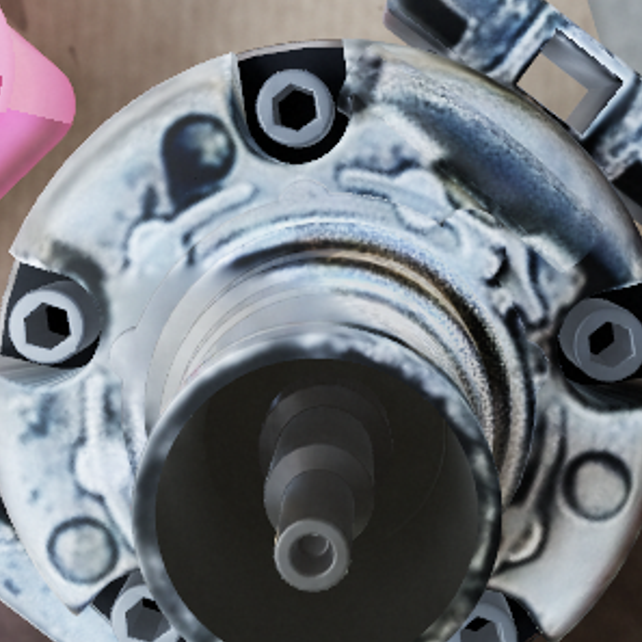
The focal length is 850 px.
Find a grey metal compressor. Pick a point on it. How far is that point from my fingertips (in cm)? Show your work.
Where the fingertips would meet: at (328, 434), depth ≈ 10.8 cm
Grey metal compressor: at (230, 305), depth ≈ 12.2 cm
Forward = object depth − fingertip depth = 12.2 − 10.8 = 1.4 cm
Right of the fingertips ≈ -1.5 cm
Down from the fingertips ≈ -1.5 cm
Straight-line distance = √(forward² + right² + down²) = √(1.4² + (-1.5)² + (-1.5)²) = 2.5 cm
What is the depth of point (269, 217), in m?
0.133
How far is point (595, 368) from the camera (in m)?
0.139
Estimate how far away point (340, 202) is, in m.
0.133
